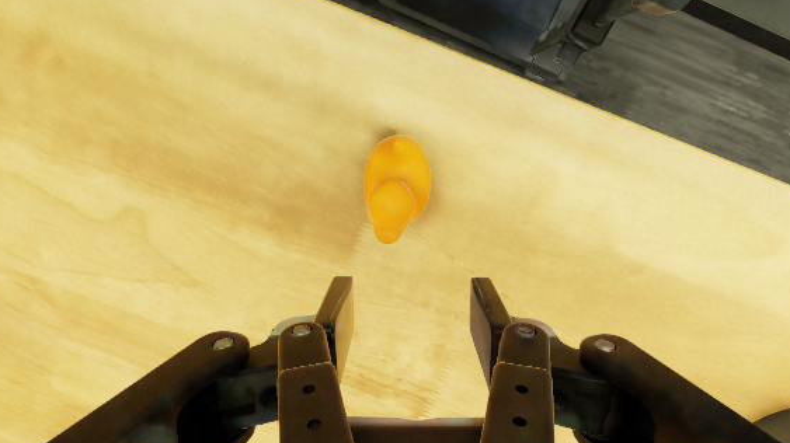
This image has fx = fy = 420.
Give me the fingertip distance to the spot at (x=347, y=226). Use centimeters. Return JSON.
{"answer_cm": 10.2}

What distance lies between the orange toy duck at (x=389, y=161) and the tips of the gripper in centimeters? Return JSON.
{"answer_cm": 8.1}

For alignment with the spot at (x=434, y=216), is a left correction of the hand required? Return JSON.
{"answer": false}

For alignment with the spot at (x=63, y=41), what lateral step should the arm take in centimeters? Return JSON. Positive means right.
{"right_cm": -19.6}

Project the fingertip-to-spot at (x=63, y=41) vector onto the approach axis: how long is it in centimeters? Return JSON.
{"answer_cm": 10.2}

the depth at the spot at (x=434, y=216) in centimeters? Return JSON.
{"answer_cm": 24.7}

